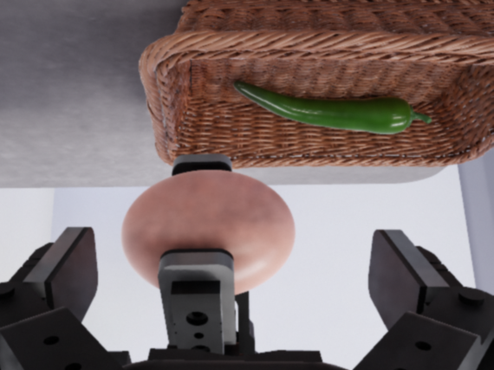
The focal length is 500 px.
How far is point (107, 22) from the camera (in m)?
0.358
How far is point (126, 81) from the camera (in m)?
0.439
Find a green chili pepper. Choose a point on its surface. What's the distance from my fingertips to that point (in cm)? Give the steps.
Where the fingertips would meet: pixel (232, 250), depth ≈ 15.6 cm
Green chili pepper: pixel (383, 119), depth ≈ 42.4 cm
Ahead = object depth - fingertip depth = 42.4 - 15.6 = 26.8 cm
Right of the fingertips ≈ 13.7 cm
Down from the fingertips ≈ -8.8 cm
Distance = √(ahead² + right² + down²) = √(26.8² + 13.7² + (-8.8)²) = 31.4 cm
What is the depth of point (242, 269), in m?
0.152
